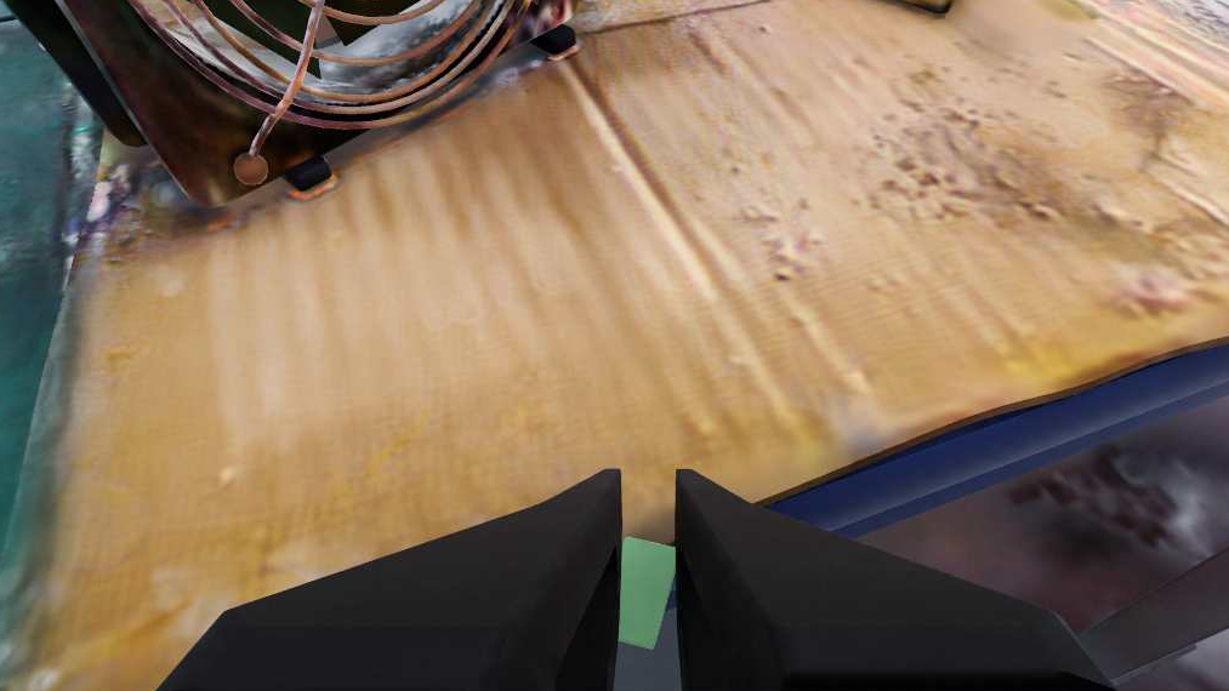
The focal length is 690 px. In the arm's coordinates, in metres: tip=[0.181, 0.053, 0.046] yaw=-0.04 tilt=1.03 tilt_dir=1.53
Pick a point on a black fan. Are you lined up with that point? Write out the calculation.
Black fan: at (141, 74)
Going straight down, the gripper lands at: (648, 523)
Error right in the picture ≈ -0.103 m
Error up in the picture ≈ 0.081 m
Picture right, in the arm's axes = (cos(yaw), sin(yaw)) = (cos(-0.04), sin(-0.04)) = (0.999, -0.040)
Picture up, in the arm's axes = (-sin(yaw), cos(yaw)) = (0.040, 0.999)
Move = error right · picture right + error up · picture up = -0.103 · (0.999, -0.040) + 0.081 · (0.040, 0.999) = (-0.100, 0.085) m
Goal = tip + move = (0.181, 0.053) + (-0.100, 0.085) = (0.081, 0.138) m
Distance to move = √((-0.100)² + 0.085²) = 0.131 m
Lined up (within 0.02 m)? 0.131 ≥ 0.02, so no
